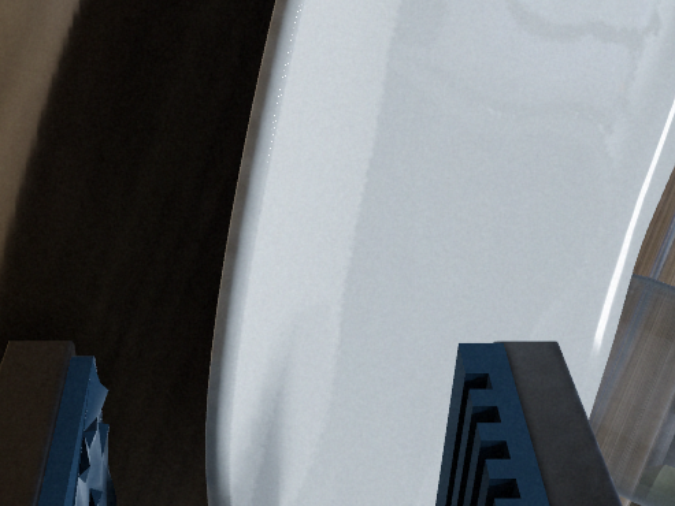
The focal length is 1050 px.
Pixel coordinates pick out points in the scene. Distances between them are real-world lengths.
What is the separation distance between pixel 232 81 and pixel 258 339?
40 mm

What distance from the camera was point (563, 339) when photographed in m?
0.25

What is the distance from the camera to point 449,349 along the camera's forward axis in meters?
0.20

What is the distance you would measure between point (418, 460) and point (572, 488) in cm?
11.0

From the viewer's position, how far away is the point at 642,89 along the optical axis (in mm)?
253

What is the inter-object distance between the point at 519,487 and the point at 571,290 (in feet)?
0.57

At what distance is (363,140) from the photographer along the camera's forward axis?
4.95 inches

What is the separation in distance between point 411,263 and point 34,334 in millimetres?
70

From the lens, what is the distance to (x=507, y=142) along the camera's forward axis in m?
0.19

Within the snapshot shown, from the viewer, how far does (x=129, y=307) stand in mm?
122

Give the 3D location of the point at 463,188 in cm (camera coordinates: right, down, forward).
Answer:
(2.1, -1.1, 17.6)

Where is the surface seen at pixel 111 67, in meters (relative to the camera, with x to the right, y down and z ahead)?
(-0.023, -0.019, 0.105)

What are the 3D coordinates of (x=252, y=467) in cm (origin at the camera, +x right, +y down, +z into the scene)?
(-0.8, 2.1, 10.3)

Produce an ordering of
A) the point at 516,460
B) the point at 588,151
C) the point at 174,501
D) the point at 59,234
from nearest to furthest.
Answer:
the point at 516,460, the point at 59,234, the point at 174,501, the point at 588,151

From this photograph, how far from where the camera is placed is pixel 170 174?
4.72 inches

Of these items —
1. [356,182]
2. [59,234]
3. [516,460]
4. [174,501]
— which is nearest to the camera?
[516,460]

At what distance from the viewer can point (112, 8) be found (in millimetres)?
102

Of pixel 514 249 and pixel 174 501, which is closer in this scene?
pixel 174 501

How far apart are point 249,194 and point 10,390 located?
26 millimetres

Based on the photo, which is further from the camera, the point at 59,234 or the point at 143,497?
the point at 143,497

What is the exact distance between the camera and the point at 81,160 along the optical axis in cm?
10.5

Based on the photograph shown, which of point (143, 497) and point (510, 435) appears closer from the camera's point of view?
point (510, 435)

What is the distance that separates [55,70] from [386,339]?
0.08m
